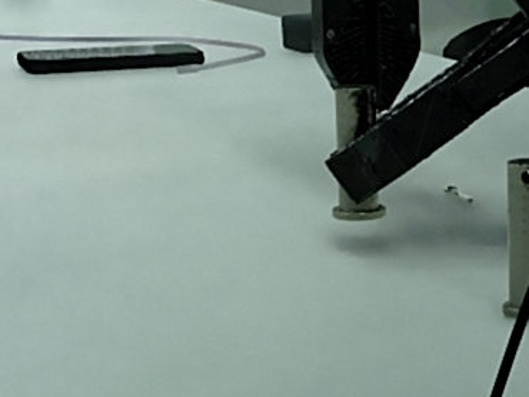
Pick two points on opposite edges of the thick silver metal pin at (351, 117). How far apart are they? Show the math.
Actual span ≈ 1.9 cm
Endpoints: (335, 117), (375, 117)
Span in pixels = 375 - 335 = 40 px
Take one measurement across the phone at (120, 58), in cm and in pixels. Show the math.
Actual span ≈ 15.1 cm
Endpoints: (18, 63), (204, 54)
Span in pixels = √((204 - 18)² + (63 - 54)²) = 186 px
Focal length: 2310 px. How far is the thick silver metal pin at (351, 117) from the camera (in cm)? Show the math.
Distance from the camera = focal length × actual span / span in pixels = 2310 × 1.9 / 40 = 109.7 cm
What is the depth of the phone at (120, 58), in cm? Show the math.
Distance from the camera = focal length × actual span / span in pixels = 2310 × 15.1 / 186 = 187.5 cm
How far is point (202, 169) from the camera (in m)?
1.375
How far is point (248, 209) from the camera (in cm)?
124.0
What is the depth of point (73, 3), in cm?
247.7
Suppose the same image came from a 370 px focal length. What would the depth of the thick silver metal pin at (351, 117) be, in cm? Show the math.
Distance from the camera = focal length × actual span / span in pixels = 370 × 1.9 / 40 = 17.6 cm
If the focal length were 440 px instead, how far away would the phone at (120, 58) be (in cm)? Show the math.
Distance from the camera = focal length × actual span / span in pixels = 440 × 15.1 / 186 = 35.7 cm
